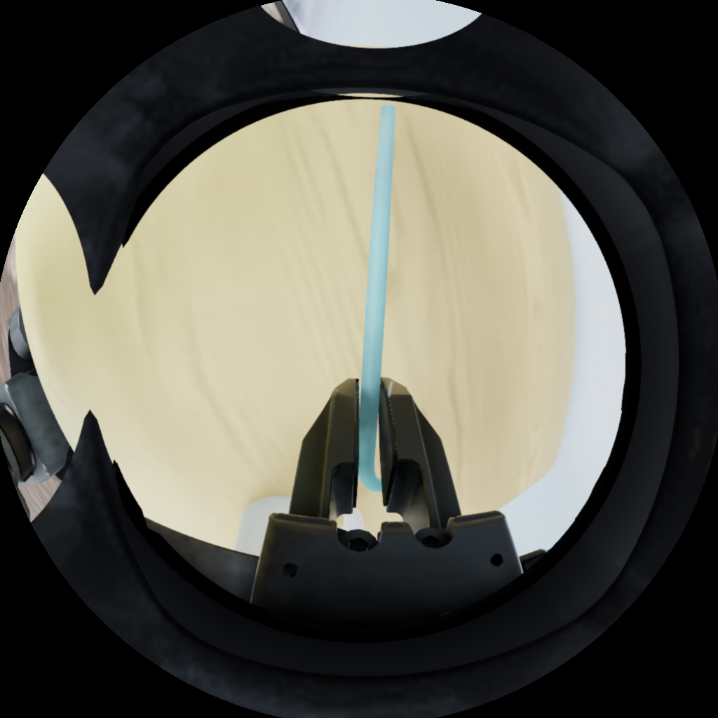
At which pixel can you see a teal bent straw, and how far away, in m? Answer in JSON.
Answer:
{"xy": [387, 143], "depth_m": 0.082}

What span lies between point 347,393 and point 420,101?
0.078m

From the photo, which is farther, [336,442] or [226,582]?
[336,442]

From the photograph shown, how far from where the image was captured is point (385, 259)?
8.9 centimetres

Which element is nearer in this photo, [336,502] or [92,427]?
[92,427]

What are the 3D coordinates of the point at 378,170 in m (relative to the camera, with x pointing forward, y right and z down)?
(0.085, 0.008, -0.078)

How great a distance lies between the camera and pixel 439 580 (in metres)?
0.021

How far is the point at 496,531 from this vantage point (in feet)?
0.085

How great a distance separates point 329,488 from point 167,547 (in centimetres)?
4.4

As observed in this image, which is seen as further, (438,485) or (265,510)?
(265,510)

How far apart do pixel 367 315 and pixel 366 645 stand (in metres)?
0.090

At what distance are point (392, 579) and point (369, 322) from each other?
0.262 ft

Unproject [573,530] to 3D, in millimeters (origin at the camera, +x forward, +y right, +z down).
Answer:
(9, 13, 10)

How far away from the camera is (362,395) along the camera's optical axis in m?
0.095

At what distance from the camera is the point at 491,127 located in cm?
0.9

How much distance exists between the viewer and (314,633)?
0.8 centimetres

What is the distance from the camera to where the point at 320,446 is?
6.7cm

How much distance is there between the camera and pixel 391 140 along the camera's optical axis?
3.26 inches
